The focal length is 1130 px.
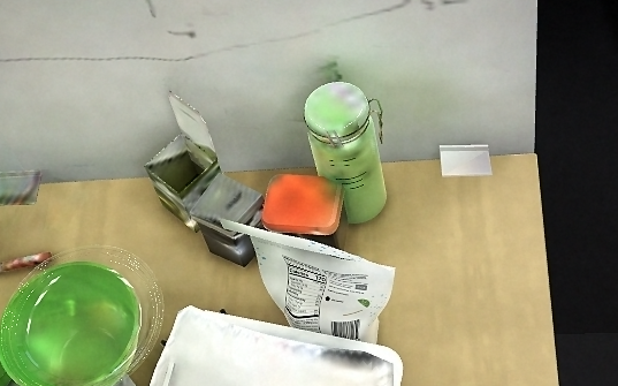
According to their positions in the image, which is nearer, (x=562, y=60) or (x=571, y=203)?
(x=571, y=203)

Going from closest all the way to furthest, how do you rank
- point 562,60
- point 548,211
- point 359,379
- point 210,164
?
point 359,379 → point 210,164 → point 548,211 → point 562,60

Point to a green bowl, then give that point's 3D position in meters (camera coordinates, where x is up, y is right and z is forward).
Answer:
(85,296), at (-0.110, -0.236, 1.181)

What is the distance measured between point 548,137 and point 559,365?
485mm

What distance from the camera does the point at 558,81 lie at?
2.28m

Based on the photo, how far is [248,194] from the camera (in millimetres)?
1219

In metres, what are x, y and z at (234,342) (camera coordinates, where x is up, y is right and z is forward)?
(-0.145, -0.072, 1.086)

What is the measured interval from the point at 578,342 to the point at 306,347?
101.1cm

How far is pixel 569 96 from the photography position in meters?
2.26

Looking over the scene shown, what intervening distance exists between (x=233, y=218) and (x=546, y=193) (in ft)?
3.53

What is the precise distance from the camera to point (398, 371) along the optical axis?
1116mm

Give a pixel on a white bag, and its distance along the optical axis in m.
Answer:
[315,303], 1.130 m

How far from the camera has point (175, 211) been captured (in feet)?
4.29

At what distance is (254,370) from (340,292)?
4.63 inches

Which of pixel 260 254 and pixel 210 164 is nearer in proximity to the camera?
pixel 260 254

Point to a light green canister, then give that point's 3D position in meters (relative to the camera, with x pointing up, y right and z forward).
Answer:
(351, 158), at (0.036, 0.044, 1.175)

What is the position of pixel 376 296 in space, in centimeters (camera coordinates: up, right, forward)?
(-10.1, 6.6, 110.3)

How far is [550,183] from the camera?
84.69 inches

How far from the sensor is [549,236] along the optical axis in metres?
2.09

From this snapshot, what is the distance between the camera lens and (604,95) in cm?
224.6
